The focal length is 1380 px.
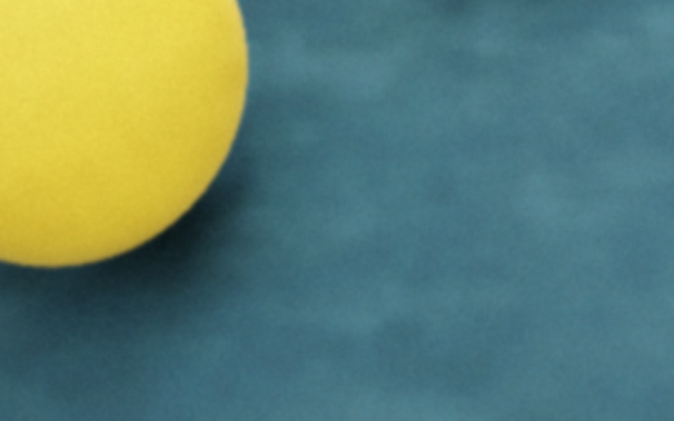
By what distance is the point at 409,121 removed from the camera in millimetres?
196

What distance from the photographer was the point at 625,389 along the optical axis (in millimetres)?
155

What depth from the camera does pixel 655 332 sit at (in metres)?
0.160

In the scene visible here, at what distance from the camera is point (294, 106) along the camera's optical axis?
204 millimetres

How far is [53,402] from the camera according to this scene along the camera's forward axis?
171mm

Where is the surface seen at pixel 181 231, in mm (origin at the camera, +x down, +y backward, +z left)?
(3, -189, 21)

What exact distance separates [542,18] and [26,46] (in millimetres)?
85

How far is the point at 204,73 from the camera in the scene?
16.6cm

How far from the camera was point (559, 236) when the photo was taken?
0.569ft

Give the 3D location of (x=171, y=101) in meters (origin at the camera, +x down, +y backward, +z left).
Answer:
(-0.013, -0.162, 0.020)

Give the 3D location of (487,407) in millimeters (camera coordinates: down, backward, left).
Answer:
(22, -157, -17)

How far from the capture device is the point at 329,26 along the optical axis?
0.218m

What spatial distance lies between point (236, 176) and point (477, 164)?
34mm

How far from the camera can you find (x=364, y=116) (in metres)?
0.199
